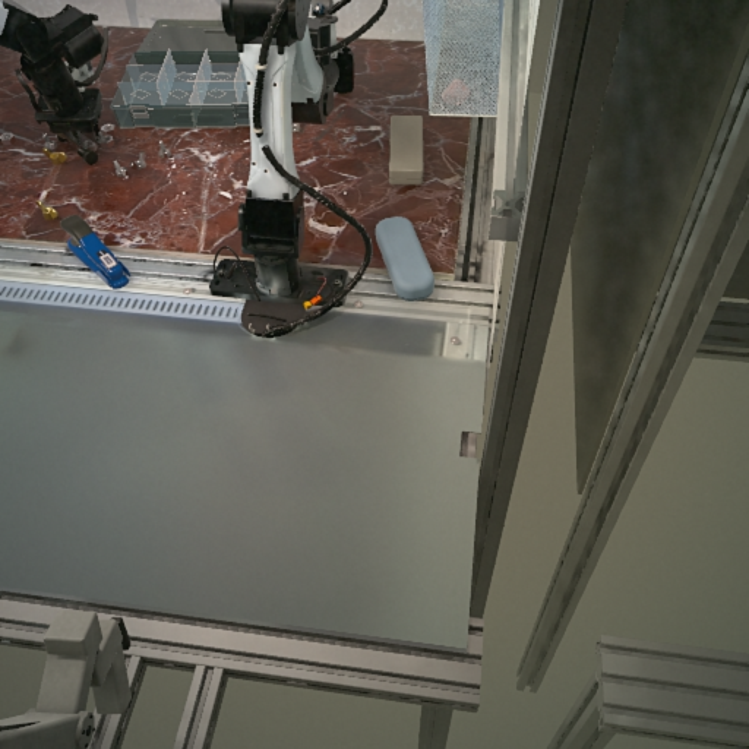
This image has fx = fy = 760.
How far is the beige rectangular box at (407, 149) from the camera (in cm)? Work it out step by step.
Actual size ~ 5.8 cm
Edge pixels: (389, 149), (422, 149)
Apparent size = 422 - 389 = 33 px
Depth = focal length * actual size / apparent size = 760 * 5.8 / 33 = 133.6 cm
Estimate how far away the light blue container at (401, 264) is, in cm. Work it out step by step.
Actual size ~ 6.0 cm
Edge pixels: (386, 265), (423, 251)
Apparent size = sqrt((423 - 386)**2 + (265 - 251)**2) = 40 px
Depth = focal length * actual size / apparent size = 760 * 6.0 / 40 = 114.0 cm
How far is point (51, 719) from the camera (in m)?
0.562
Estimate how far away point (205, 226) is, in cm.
123.9
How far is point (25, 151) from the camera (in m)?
1.383
